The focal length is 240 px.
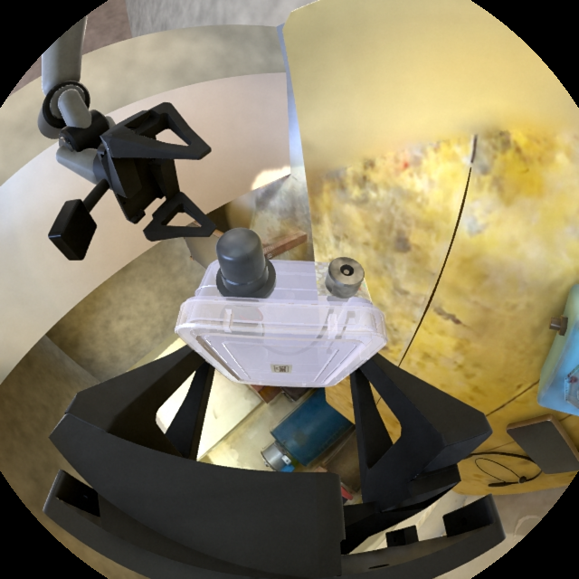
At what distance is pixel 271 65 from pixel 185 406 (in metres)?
1.279

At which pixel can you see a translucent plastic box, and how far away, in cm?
(308, 339), 6.8 cm

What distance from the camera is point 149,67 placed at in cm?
45.4

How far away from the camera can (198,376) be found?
3.91 inches

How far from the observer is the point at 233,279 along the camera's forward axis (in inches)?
2.53

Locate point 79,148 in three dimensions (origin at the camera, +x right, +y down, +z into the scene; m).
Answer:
(-0.223, -0.149, 0.145)

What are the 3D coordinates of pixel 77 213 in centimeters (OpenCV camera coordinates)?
(-18.0, -6.5, 13.4)

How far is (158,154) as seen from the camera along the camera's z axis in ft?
0.425

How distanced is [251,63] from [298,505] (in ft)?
4.045

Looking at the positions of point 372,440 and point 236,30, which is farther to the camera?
point 236,30

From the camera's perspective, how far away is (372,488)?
0.065 meters

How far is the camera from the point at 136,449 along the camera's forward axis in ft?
0.110

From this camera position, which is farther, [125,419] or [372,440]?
[372,440]

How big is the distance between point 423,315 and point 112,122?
0.415 meters

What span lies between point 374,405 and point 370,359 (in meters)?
0.026

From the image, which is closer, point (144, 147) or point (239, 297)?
point (239, 297)

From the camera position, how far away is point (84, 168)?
158mm

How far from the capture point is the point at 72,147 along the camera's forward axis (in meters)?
0.141
